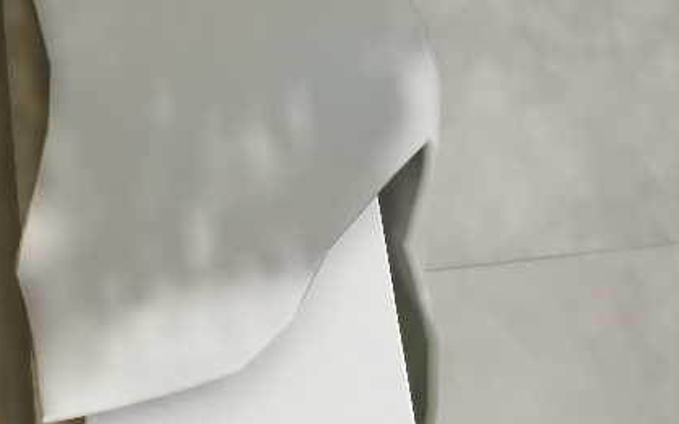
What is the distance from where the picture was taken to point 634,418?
109.9 centimetres

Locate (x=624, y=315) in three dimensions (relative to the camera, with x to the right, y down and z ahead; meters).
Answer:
(0.274, 0.100, 1.120)

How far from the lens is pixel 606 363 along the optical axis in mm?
1106

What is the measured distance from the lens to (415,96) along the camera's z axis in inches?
7.85

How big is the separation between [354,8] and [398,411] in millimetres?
73

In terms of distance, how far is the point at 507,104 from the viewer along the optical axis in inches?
45.29

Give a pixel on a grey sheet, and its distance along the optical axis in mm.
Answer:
(147, 0), 196 mm

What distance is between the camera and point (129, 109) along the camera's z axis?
0.618 feet

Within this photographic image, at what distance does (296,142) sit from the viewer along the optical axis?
0.19 metres

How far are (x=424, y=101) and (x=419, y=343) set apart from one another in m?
0.06

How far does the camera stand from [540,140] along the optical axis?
114.7 centimetres

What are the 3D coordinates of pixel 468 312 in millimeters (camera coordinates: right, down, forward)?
(122, 97, 1094)

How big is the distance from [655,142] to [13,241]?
905 millimetres

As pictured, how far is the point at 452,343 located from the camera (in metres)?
1.08
